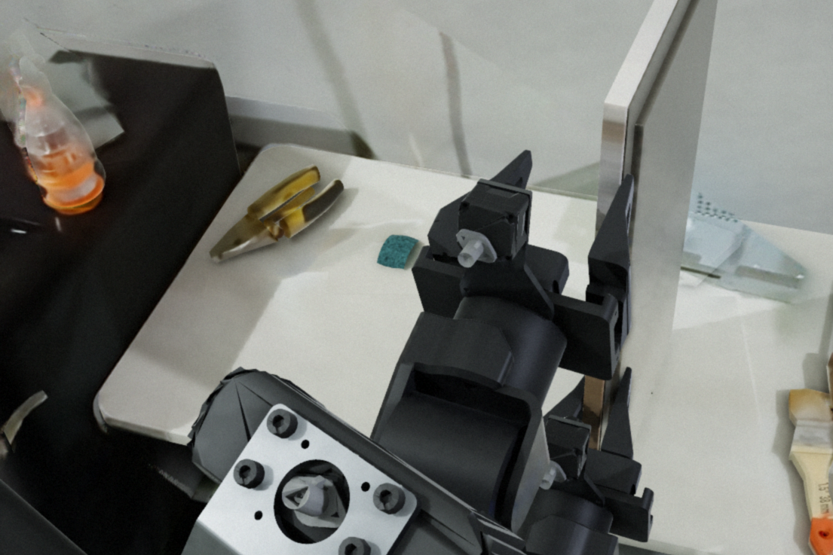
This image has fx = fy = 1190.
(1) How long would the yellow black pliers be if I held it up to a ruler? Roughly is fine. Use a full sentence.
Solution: Measured end to end, the yellow black pliers is approximately 5 in.
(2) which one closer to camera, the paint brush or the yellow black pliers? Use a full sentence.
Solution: Looking at the paint brush and the yellow black pliers, what sits nearer the lens is the paint brush.
